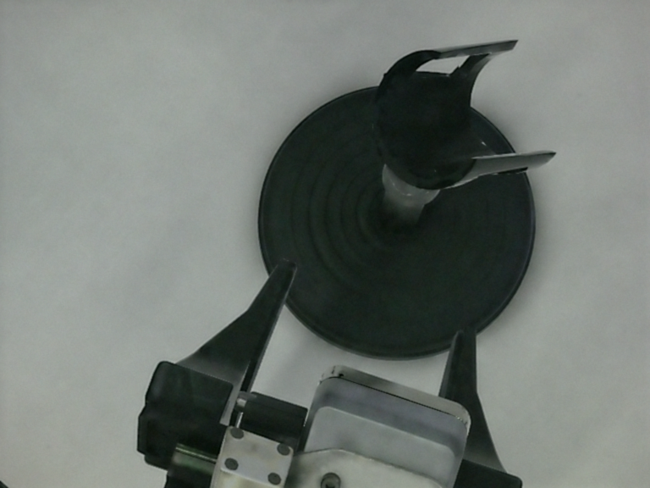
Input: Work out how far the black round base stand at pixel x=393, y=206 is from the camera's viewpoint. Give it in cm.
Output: 78.8
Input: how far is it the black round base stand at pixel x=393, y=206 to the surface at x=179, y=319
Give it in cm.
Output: 12.5
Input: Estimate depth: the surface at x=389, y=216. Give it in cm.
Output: 81.6
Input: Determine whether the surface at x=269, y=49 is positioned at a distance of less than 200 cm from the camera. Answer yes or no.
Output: yes
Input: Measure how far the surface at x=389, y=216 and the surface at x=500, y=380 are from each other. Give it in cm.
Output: 9.5
